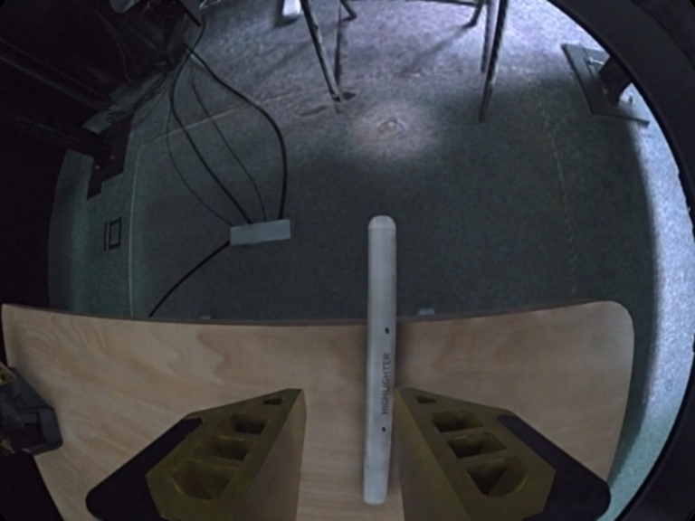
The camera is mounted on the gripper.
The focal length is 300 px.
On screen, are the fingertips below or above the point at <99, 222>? below
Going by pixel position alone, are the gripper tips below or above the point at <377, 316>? below
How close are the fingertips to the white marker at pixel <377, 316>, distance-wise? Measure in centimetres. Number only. 4.3
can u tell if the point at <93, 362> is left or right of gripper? left
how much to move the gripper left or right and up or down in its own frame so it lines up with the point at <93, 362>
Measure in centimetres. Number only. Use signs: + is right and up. -21.9, -6.9
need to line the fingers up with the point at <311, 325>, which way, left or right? left
